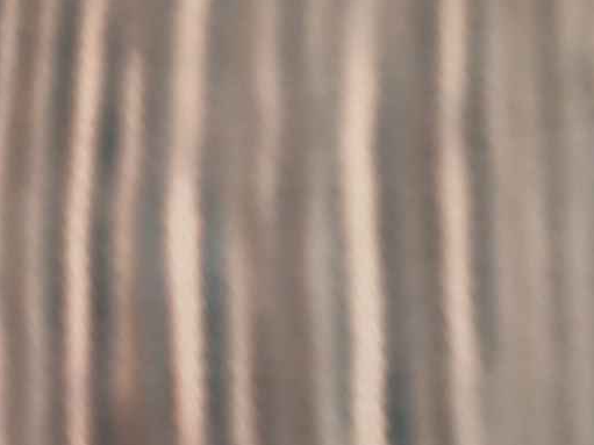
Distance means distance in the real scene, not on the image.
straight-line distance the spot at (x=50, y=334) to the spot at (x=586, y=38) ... 47 millimetres
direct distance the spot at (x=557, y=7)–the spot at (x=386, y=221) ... 21 millimetres
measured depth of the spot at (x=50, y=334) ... 50 millimetres
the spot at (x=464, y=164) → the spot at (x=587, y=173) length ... 9 millimetres
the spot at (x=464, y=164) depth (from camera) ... 48 millimetres
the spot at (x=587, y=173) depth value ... 47 millimetres
